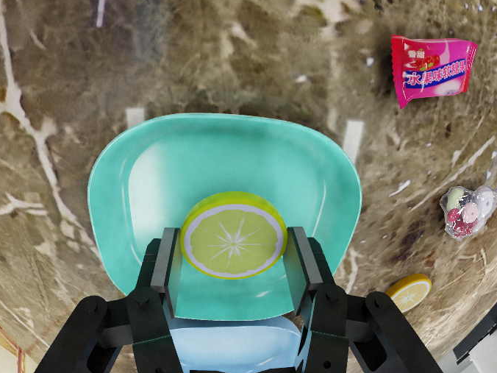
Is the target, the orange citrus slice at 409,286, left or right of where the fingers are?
right
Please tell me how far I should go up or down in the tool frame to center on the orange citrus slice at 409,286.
down by 7.3 cm
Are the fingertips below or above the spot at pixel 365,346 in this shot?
above
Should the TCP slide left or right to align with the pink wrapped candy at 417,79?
right
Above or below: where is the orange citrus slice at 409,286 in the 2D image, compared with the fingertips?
below
